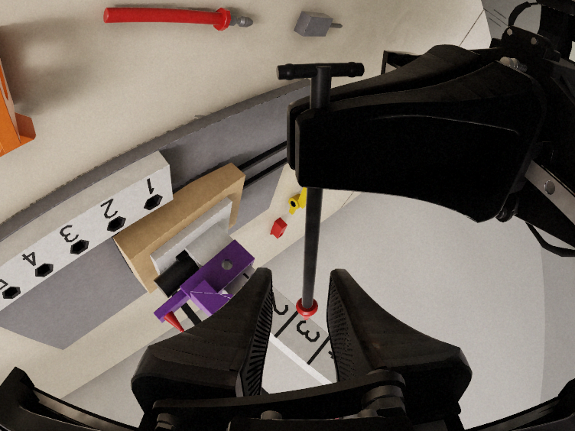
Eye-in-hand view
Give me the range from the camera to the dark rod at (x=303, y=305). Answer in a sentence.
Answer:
Relative to the camera, the dark rod at (x=303, y=305) sits at a depth of 0.14 metres.
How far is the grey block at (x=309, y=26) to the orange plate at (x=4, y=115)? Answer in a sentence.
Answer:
Measured in 3D, the distance from the grey block at (x=309, y=26) to the orange plate at (x=4, y=115) is 0.17 metres.
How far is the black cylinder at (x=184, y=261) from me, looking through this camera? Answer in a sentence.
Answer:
The black cylinder at (x=184, y=261) has a depth from the camera of 0.20 metres.
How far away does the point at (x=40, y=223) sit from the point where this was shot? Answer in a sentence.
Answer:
From where the picture was taken, the point at (x=40, y=223) is about 0.12 metres away.
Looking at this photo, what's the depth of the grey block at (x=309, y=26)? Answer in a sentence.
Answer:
The grey block at (x=309, y=26) has a depth from the camera of 0.16 metres.
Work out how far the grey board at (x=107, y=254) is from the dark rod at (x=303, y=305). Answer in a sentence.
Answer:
Going straight from the grey board at (x=107, y=254) to the dark rod at (x=303, y=305) covers 0.14 metres.
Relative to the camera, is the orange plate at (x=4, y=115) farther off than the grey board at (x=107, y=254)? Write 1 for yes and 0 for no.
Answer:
0
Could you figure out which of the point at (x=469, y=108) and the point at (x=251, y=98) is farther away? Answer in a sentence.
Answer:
As for the point at (x=469, y=108) and the point at (x=251, y=98), the farther away is the point at (x=251, y=98).
